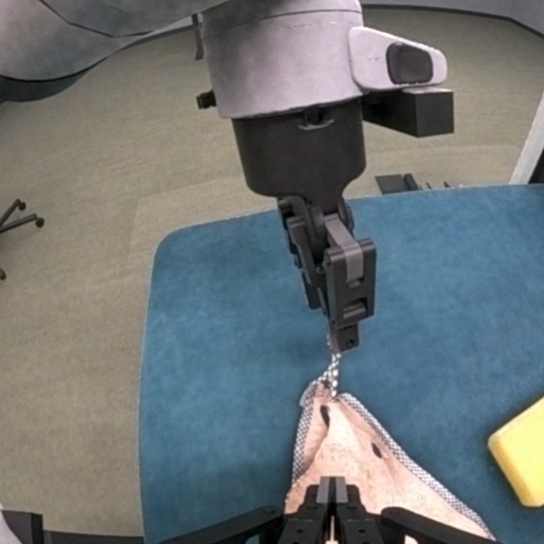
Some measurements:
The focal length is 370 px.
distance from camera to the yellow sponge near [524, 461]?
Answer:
~19.3 centimeters
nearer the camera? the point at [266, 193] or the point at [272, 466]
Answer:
The point at [266, 193]
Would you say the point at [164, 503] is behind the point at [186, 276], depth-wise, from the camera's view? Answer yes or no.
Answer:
No
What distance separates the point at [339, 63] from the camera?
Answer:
~15.4 centimeters
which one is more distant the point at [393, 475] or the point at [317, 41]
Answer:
The point at [393, 475]
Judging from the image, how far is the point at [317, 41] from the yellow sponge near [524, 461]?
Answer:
~29.6 centimeters
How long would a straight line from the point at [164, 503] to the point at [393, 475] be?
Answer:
~18.5 centimeters
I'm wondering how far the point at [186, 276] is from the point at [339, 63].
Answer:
~28.8 centimeters
